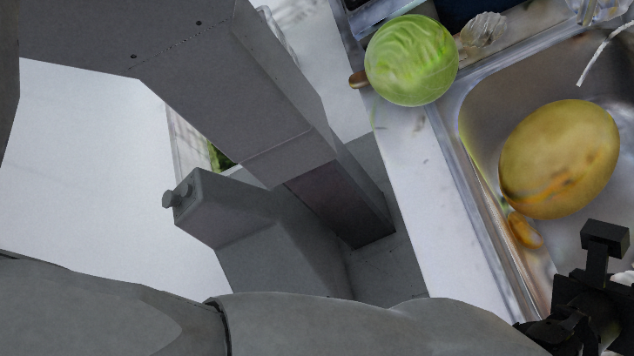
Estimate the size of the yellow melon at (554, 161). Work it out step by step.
True span: about 20.8 cm
Edge pixels: (511, 206), (606, 110)
Apparent span = sqrt((606 - 511)^2 + (206 - 110)^2) = 135 px
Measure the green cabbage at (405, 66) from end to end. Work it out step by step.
True span: about 13.6 cm
Edge pixels: (378, 93), (445, 27)
Apparent span = sqrt((445 - 378)^2 + (93 - 27)^2) = 94 px
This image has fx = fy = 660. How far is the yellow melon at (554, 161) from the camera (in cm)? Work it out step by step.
Distance = focal length * true span / apparent span = 660 * 20.8 / 135 = 101.7 cm
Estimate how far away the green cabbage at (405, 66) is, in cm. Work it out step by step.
Distance = focal length * true span / apparent span = 660 * 13.6 / 94 = 95.5 cm
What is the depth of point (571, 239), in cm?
106.1
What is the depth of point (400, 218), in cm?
161.8
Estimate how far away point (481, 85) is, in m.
1.039
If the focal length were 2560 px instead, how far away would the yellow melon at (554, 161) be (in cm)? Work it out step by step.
Distance = focal length * true span / apparent span = 2560 * 20.8 / 135 = 394.4 cm
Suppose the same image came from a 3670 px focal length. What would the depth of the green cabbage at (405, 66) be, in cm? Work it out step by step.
Distance = focal length * true span / apparent span = 3670 * 13.6 / 94 = 531.0 cm
